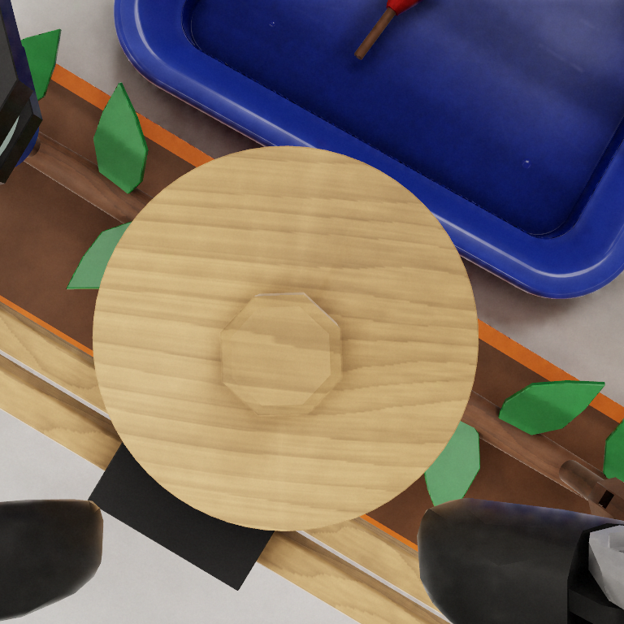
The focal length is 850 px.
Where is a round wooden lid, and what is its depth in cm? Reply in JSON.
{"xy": [328, 307], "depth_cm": 12.8}
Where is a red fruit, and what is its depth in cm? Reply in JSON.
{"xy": [387, 16], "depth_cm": 34.1}
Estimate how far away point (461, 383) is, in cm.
13.7
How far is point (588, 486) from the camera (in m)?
0.254
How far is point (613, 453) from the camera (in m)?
0.282
